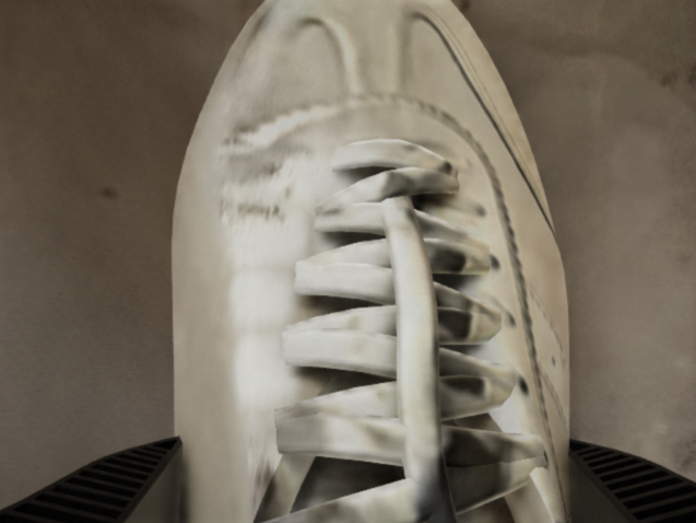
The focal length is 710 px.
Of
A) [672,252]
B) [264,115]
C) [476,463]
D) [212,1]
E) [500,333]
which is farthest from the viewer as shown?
[212,1]

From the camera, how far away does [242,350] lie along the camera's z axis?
0.419ft

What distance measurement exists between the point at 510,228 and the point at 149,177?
6.27 inches

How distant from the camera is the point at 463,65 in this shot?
0.570 ft

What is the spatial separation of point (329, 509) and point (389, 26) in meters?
0.12

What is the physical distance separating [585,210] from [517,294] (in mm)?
120

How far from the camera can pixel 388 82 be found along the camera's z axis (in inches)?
6.45

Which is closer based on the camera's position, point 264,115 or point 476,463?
point 476,463

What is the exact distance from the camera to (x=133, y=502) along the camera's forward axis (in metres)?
0.12

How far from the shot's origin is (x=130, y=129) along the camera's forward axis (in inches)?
10.17

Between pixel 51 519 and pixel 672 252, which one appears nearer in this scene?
pixel 51 519

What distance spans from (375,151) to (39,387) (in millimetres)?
138

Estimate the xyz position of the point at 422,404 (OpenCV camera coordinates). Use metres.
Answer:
(0.011, 0.022, 0.107)

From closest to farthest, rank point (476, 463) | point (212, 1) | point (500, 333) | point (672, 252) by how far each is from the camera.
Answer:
point (476, 463) → point (500, 333) → point (672, 252) → point (212, 1)

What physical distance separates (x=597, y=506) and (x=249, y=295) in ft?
0.24

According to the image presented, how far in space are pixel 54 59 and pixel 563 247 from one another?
0.18 metres

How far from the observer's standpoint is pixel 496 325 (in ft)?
0.43

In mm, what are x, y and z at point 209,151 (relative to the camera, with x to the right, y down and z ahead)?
(-33, -26, 170)

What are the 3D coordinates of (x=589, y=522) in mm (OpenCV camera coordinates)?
(44, 48, 129)

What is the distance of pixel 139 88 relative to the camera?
0.26m

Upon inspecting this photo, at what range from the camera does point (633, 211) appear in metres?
0.24

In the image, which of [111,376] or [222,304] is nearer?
[222,304]

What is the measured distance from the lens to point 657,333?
0.23 metres
